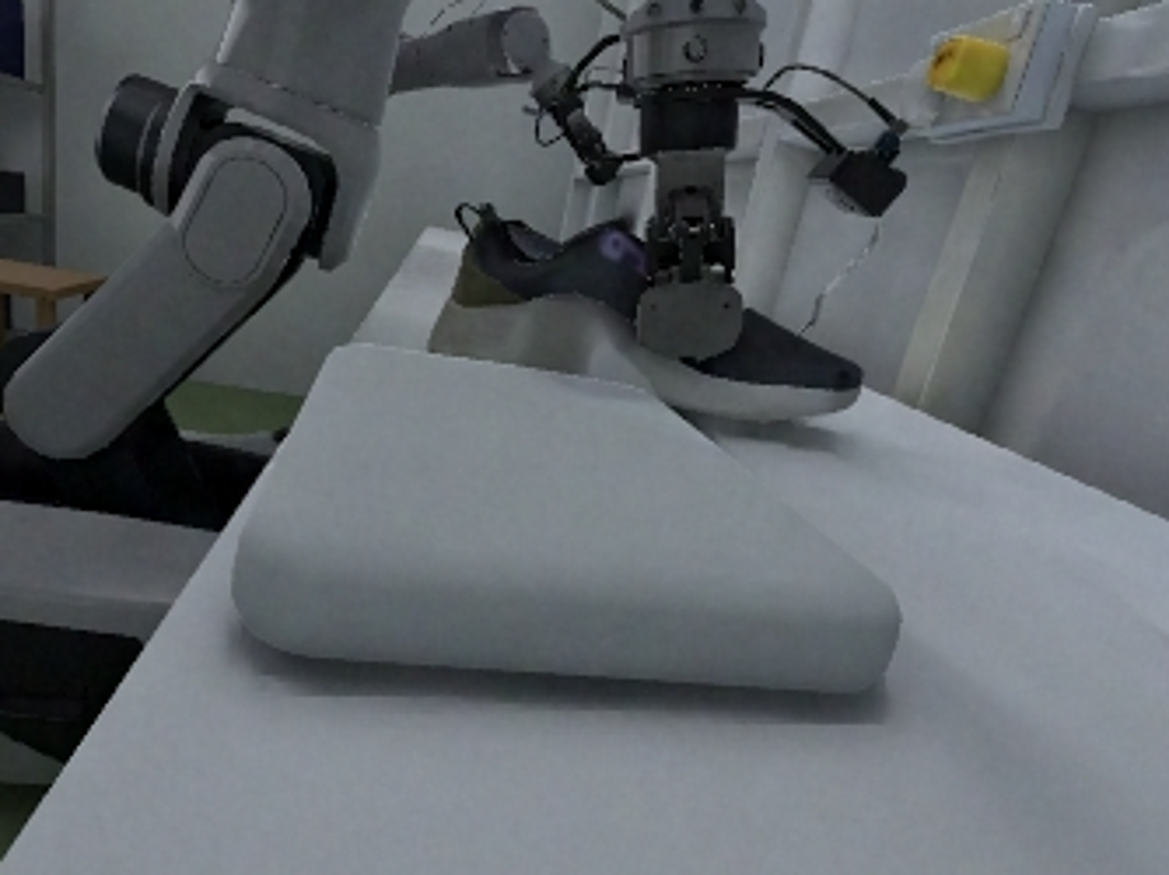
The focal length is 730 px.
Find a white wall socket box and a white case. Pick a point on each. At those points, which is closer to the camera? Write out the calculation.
White wall socket box: at (1044, 22), depth ≈ 54.6 cm
White case: at (421, 449), depth ≈ 21.0 cm
Compare the depths: 21.0 < 54.6
Answer: white case
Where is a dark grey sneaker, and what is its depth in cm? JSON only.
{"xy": [558, 313], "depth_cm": 43.3}
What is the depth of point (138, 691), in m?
0.138
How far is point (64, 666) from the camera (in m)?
0.842
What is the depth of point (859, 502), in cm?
35.1
